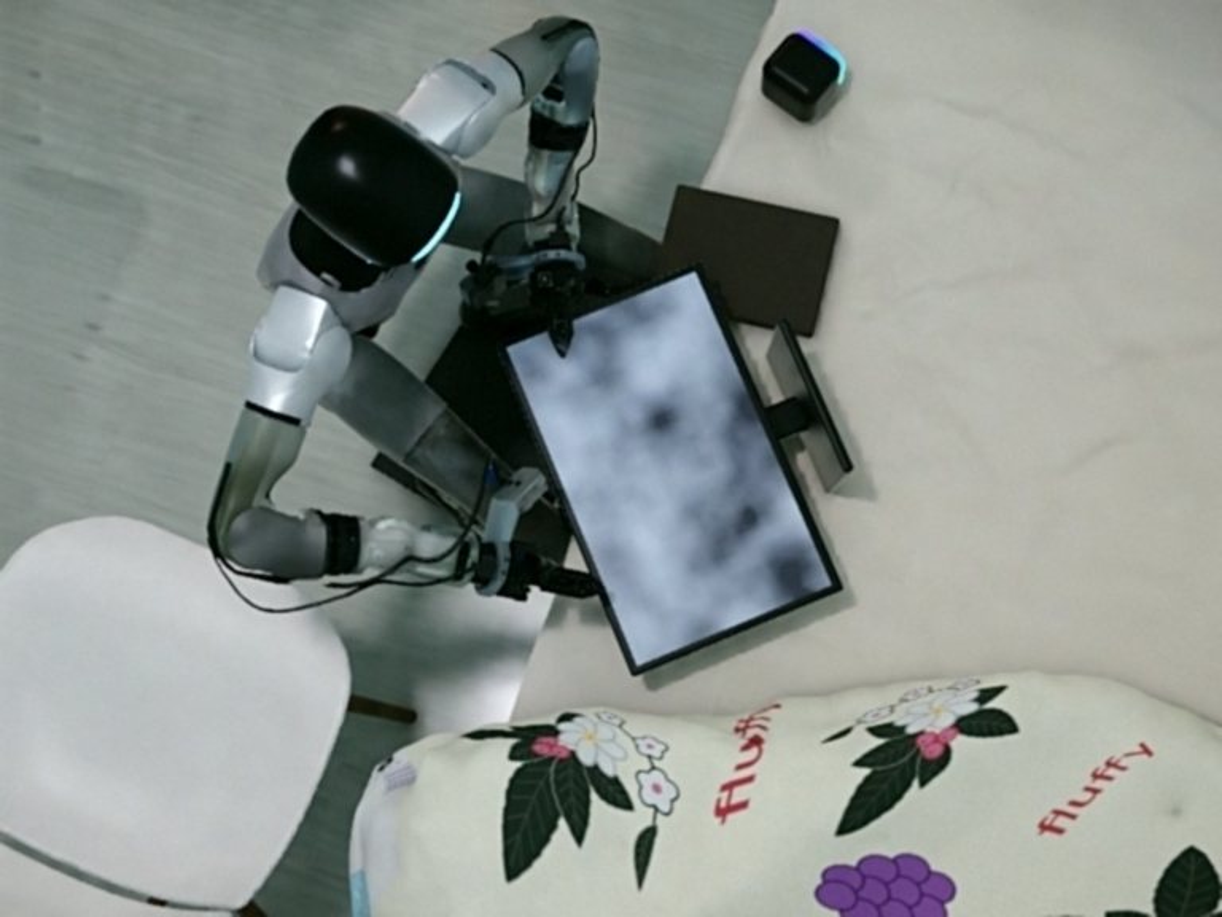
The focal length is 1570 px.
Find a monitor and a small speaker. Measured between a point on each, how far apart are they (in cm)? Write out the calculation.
Monitor: pixel (619, 430), depth ~ 172.8 cm
Small speaker: pixel (807, 59), depth ~ 183.8 cm
Difference in the image plane ~ 49.0 cm
Depth difference = 183.8 - 172.8 = 11.0 cm
Straight-line distance = sqrt(difference in the image plane**2 + depth difference**2) = sqrt(49.0**2 + 11.0**2) = 50.2 cm
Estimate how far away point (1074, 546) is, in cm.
178.0
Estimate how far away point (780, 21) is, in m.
1.936
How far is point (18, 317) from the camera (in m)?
2.389
